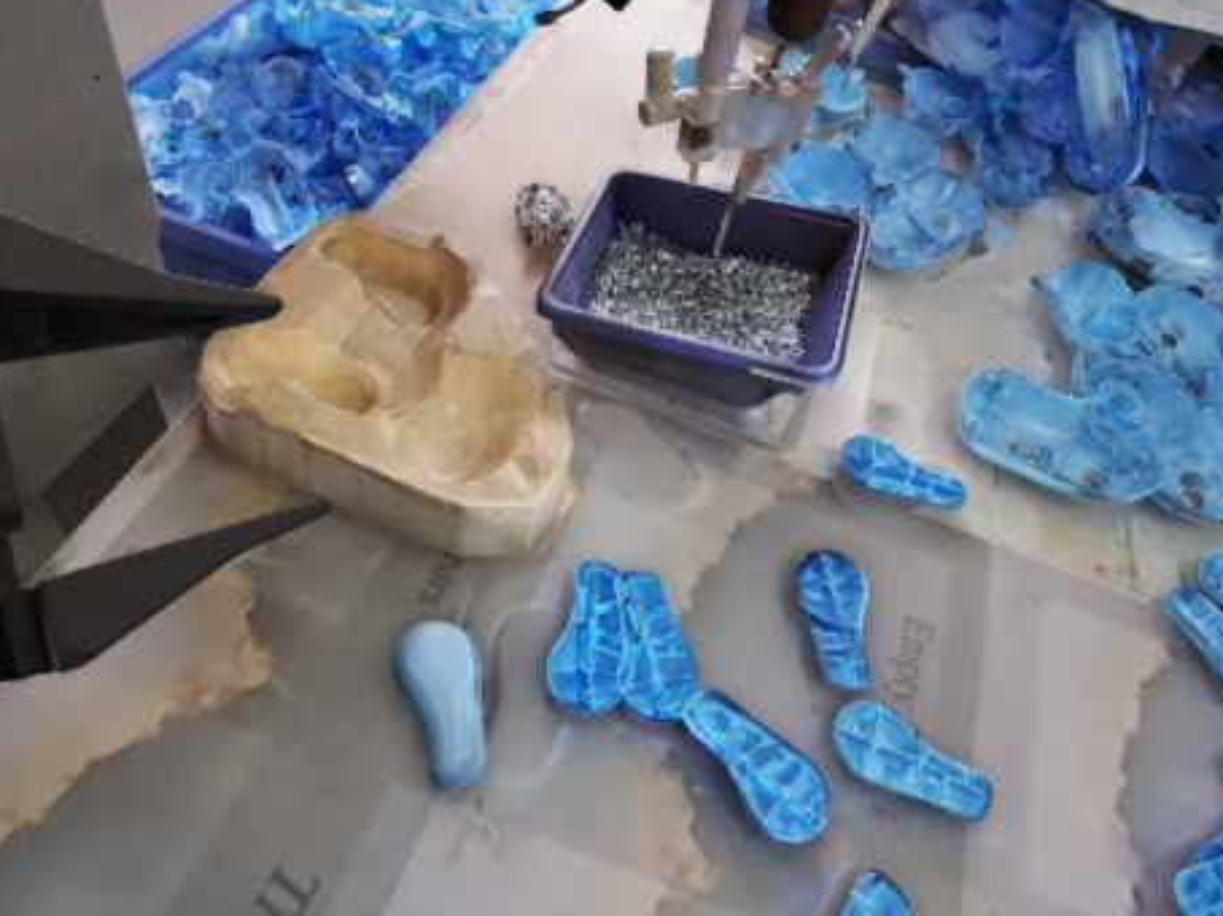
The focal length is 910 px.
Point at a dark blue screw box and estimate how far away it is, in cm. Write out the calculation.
Pixel: (747, 378)
Endpoints: (550, 269), (850, 331)
Apparent span = √((850 - 550)² + (331 - 269)²) = 306 px
Physical span ≈ 16.5 cm
Distance from the camera = focal length · physical span / apparent span = 910 · 16.5 / 306 = 49.1 cm
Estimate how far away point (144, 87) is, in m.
1.038
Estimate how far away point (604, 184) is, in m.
0.553
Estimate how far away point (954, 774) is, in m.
0.409
